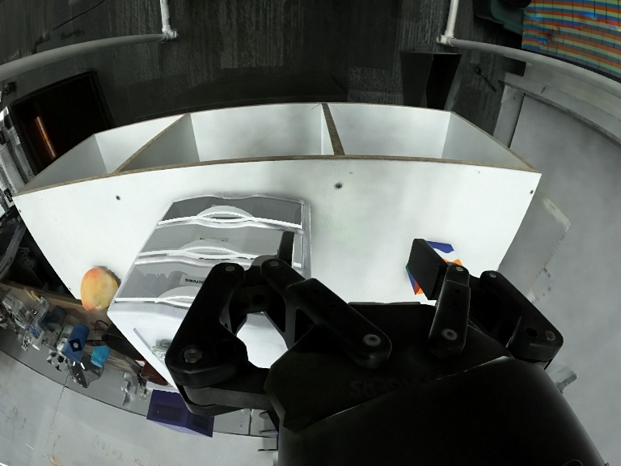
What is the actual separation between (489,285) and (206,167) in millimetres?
290

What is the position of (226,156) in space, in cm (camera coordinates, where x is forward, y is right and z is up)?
(58.9, -19.4, 17.7)

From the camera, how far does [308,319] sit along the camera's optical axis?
0.098m

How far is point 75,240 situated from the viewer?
35.2cm

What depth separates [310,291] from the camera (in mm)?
89

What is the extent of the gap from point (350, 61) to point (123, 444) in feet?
6.281

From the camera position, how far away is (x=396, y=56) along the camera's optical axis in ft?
2.867

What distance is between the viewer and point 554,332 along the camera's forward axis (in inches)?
2.77

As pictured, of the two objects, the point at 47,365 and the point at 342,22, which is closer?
the point at 342,22

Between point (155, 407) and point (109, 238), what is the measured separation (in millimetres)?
605

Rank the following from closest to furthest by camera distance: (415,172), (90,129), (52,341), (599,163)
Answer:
(415,172), (599,163), (52,341), (90,129)

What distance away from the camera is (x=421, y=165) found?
0.290m

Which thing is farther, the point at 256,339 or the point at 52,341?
the point at 52,341

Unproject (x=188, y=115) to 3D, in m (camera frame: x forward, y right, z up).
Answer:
(0.509, -0.265, 0.257)

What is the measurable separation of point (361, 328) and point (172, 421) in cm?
83.4

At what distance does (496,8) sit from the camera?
55.1 centimetres

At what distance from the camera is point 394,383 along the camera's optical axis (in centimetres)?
6.2
